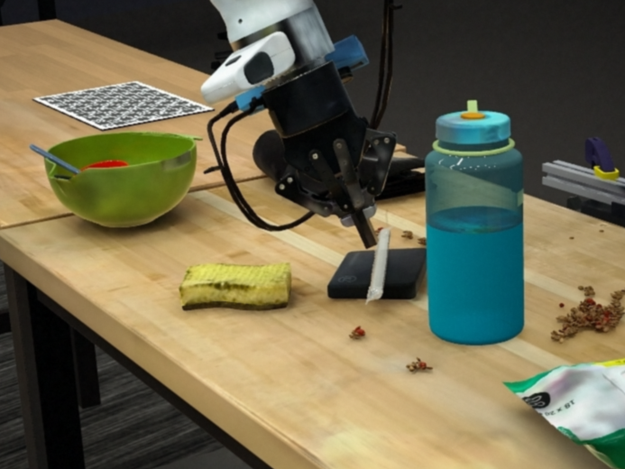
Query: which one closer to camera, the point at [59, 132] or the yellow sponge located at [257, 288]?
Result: the yellow sponge located at [257, 288]
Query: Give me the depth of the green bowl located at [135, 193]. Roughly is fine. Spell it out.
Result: six feet
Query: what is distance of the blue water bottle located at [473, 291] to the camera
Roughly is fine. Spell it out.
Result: four feet
